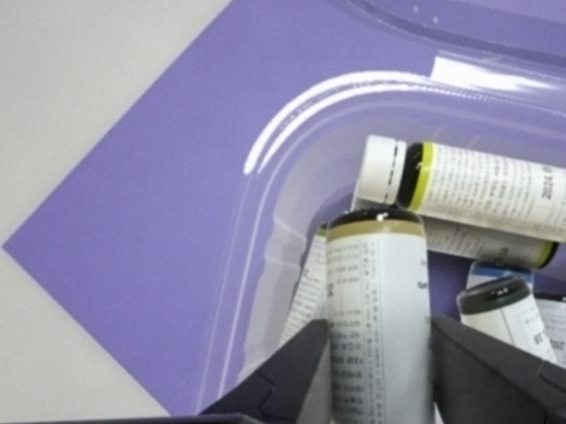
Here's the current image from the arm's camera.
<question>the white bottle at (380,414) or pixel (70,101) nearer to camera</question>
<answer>I'd say the white bottle at (380,414).</answer>
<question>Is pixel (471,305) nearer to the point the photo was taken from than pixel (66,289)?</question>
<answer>yes</answer>
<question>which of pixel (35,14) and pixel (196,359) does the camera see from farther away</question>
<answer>Probably pixel (35,14).</answer>
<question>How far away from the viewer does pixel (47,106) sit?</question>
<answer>Roughly 212 millimeters.</answer>
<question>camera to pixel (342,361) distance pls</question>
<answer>91 millimeters.</answer>
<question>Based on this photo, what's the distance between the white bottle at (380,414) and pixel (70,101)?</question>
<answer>Roughly 189 millimeters in a straight line.</answer>
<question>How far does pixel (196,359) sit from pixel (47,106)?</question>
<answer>I get 127 millimeters.</answer>
